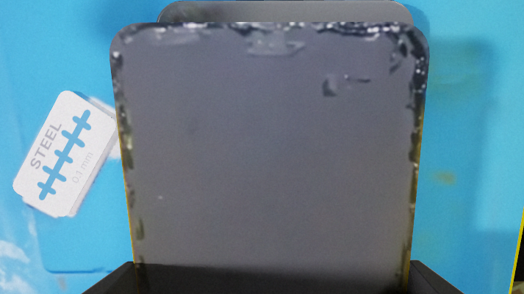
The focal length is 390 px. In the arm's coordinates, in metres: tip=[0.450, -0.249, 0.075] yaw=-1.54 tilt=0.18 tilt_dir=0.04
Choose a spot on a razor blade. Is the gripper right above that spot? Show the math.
Razor blade: at (60, 155)
Where the gripper would land: (274, 242)
Gap right in the image: about -0.069 m
Gap up in the image: about 0.028 m
Image right, in the arm's axes = (cos(yaw), sin(yaw)) = (cos(-1.54), sin(-1.54)) = (0.031, -1.000)
Image up, in the arm's axes = (-sin(yaw), cos(yaw)) = (1.000, 0.031)
Move = gap right * image right + gap up * image up = -0.069 * (0.031, -1.000) + 0.028 * (1.000, 0.031) = (0.026, 0.070) m
Goal = tip + move = (0.450, -0.249) + (0.026, 0.070) = (0.476, -0.179) m
Distance to move = sqrt(0.026^2 + 0.070^2) = 0.075 m
Lined up (within 0.02 m)? 0.075 >= 0.02, so no
